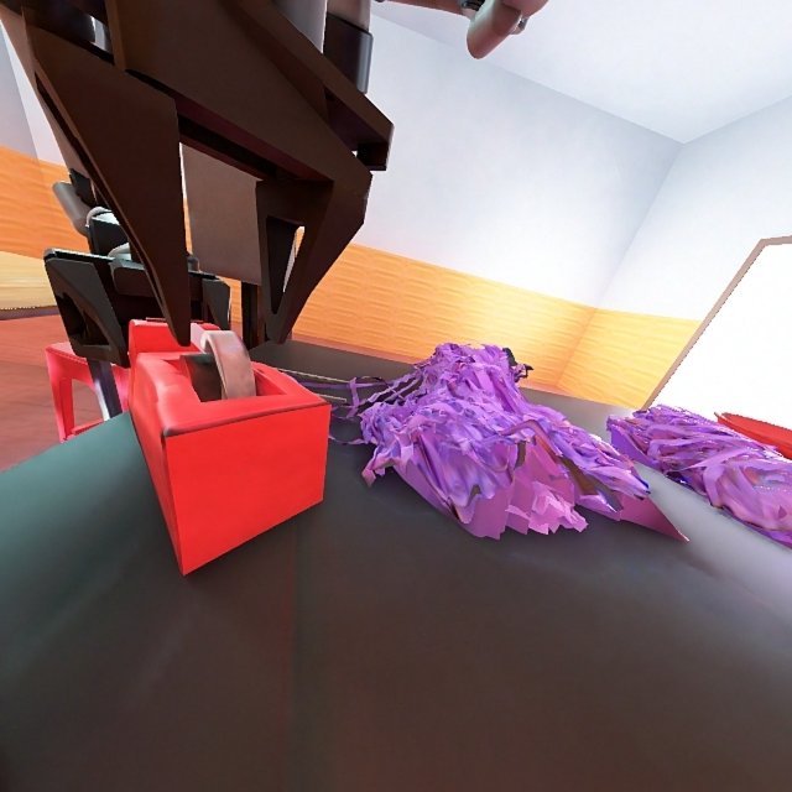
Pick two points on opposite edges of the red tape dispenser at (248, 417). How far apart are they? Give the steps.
True span ≈ 8.9 cm
Edges: (142, 452), (316, 395)
Apparent span = √((316 − 142)² + (452 − 395)²) = 183 px
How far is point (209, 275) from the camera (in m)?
0.231
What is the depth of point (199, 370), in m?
0.111
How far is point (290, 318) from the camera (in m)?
0.124
